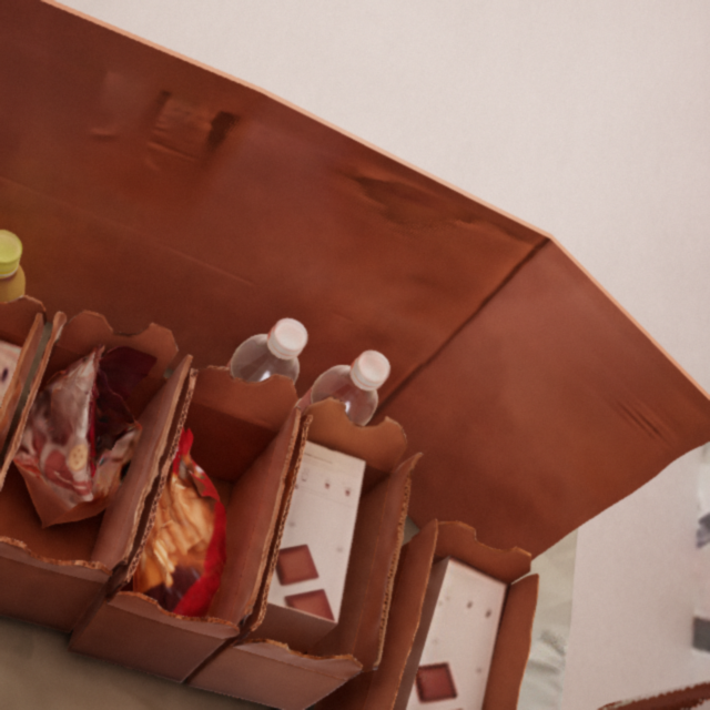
Q1. Quick one: depth of the red pouch @ 59,476?
A1. It's 1084 millimeters away.

Q2. farther from camera: point 560,637 than point 485,652?
A2. Yep.

Q3. Straight-line distance, point 50,231 to point 138,216?
A3. I'd say 97 millimeters.

Q4. Taking depth into account, what's the distance between the red pouch @ 59,476 and point 111,621?
A4. Around 138 millimeters.

Q5. How far is point 368,657 from me, looking through this camera?
A5. It's roughly 1041 millimeters from the lens.

Q6. Estimate depth: point 386,426.
A6. Somewhere near 1147 millimeters.

Q7. Estimate the camera's range to point 111,621.
A7. About 1041 millimeters from the camera.

